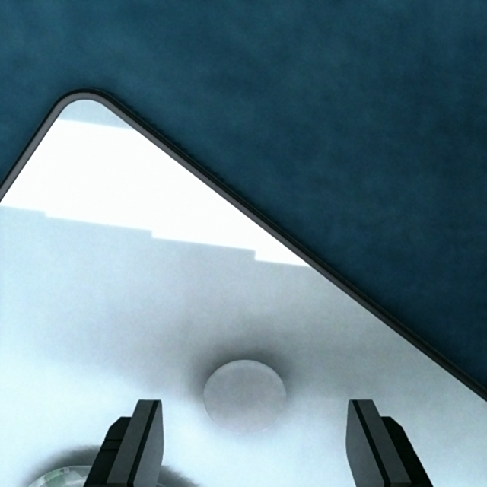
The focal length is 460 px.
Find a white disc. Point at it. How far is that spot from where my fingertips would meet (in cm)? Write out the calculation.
Where the fingertips would meet: pixel (255, 427), depth: about 14.9 cm
White disc: pixel (245, 394), depth: about 16.1 cm
Ahead = object depth - fingertip depth = 16.1 - 14.9 = 1.2 cm
Right of the fingertips: about -0.3 cm
Down from the fingertips: about -0.7 cm
Straight-line distance = sqrt(ahead^2 + right^2 + down^2) = sqrt(1.2^2 + (-0.3)^2 + (-0.7)^2) = 1.4 cm
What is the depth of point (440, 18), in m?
0.144
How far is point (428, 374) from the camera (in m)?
0.174
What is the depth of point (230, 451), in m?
0.183
